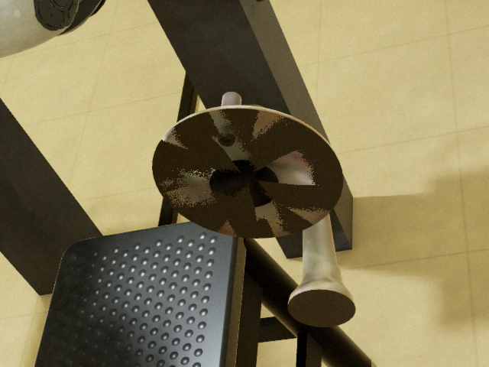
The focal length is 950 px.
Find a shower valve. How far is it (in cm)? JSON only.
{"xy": [186, 141], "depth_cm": 71.0}
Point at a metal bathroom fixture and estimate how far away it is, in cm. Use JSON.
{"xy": [318, 306], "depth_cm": 86.1}
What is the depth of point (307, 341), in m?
1.487
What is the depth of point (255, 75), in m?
1.511
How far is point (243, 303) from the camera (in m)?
1.318
